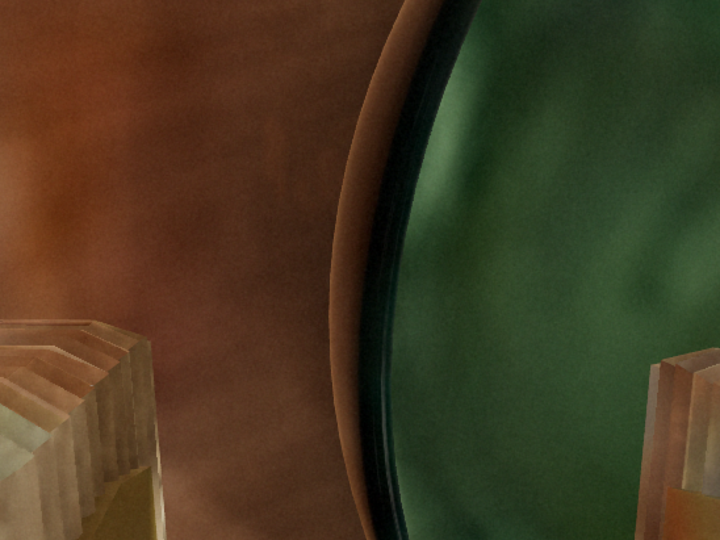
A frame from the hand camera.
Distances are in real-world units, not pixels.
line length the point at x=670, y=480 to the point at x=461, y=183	10.2cm
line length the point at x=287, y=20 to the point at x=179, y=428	7.1cm
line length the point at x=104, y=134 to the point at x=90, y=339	9.1cm
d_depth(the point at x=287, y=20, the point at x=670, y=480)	8.5cm
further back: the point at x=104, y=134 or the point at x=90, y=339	the point at x=104, y=134
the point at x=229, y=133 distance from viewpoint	19.6cm
